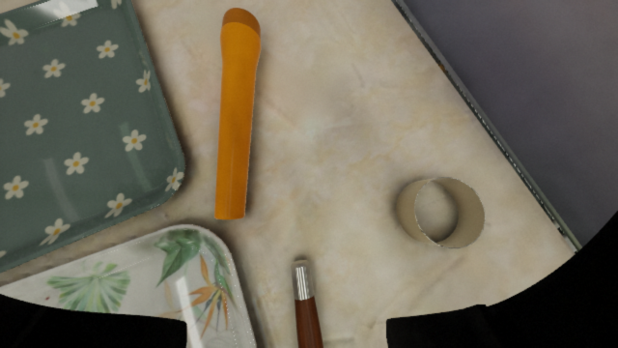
<question>which closer to fingertip, the scraper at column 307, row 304 or the long orange stick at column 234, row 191
(A) the scraper
(B) the long orange stick</question>
<answer>(A)</answer>
<question>What's the left/right, up/down, in/out move that gets the jaws onto the metal ring cutter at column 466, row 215?
(A) 17.6 cm to the right, 1.8 cm up and 11.5 cm forward
(B) 17.6 cm to the left, 1.8 cm up and 11.5 cm forward</question>
<answer>(A)</answer>
<question>Report the distance the point at column 519, row 233 lies ahead of the fingertips along the gripper's heading.
(A) 51.7 cm
(B) 12.3 cm
(C) 106.0 cm
(D) 25.2 cm</question>
<answer>(B)</answer>
<question>right of the claw: the point at column 519, row 233?
(A) Yes
(B) No</question>
<answer>(A)</answer>
<question>Which direction, left or right, aligns the end effector with the point at column 311, row 256?
(A) right
(B) left</question>
<answer>(A)</answer>
<question>So is the point at column 118, row 269 left of the fingers, or right of them?
(A) right
(B) left</question>
<answer>(B)</answer>
<question>How much more forward travel do the fingers need to be level with the point at column 311, row 256?
(A) 3.5 cm
(B) 6.5 cm
(C) 11.8 cm</question>
<answer>(C)</answer>
